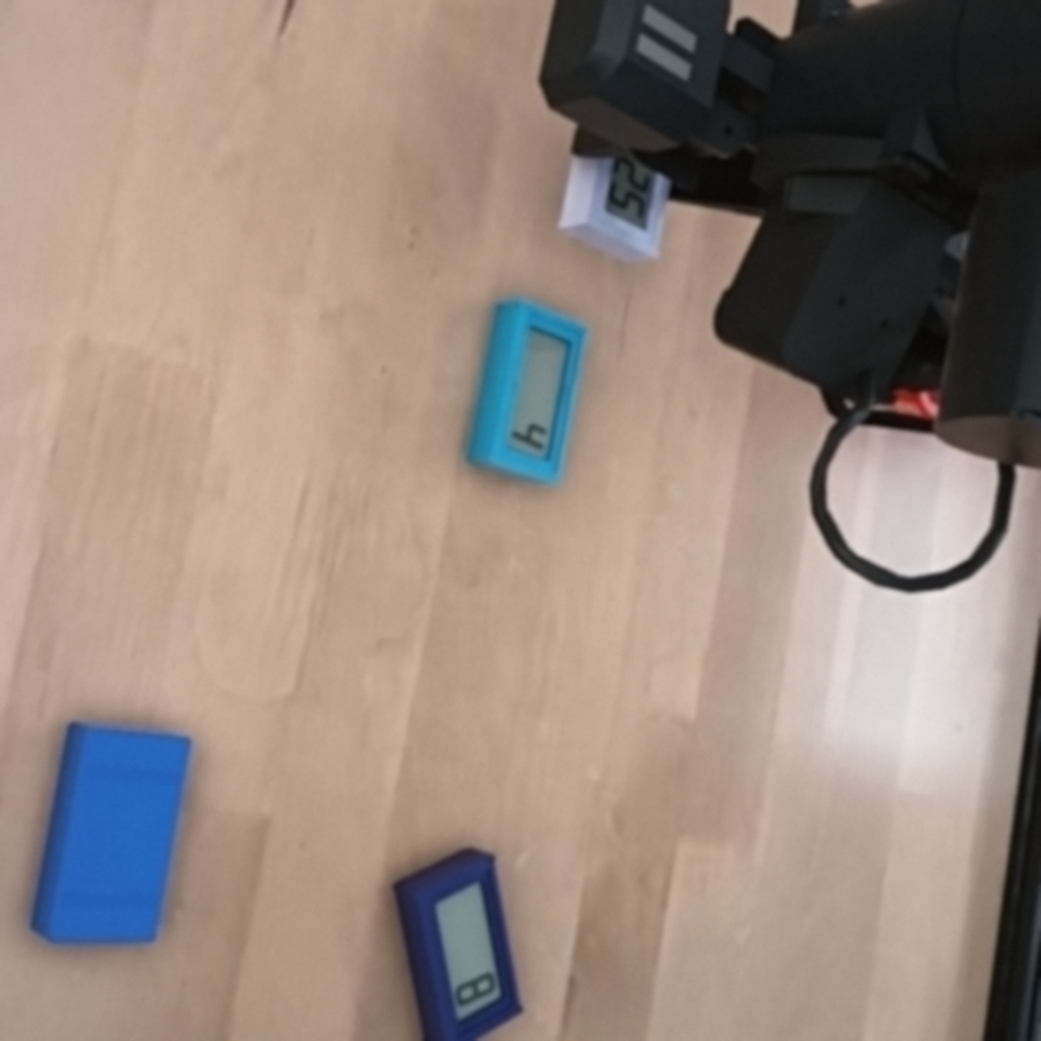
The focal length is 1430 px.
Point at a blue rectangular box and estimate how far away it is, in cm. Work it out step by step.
Pixel: (87, 880)
Opposite edges: (91, 943), (130, 726)
Size in pixels = √((130 - 91)² + (943 - 726)²) = 220 px
True size ≈ 6.2 cm
Depth = focal length × true size / size in pixels = 1430 × 6.2 / 220 = 40.3 cm
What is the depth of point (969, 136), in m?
0.368
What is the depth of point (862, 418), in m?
0.397
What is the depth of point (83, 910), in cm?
40.3
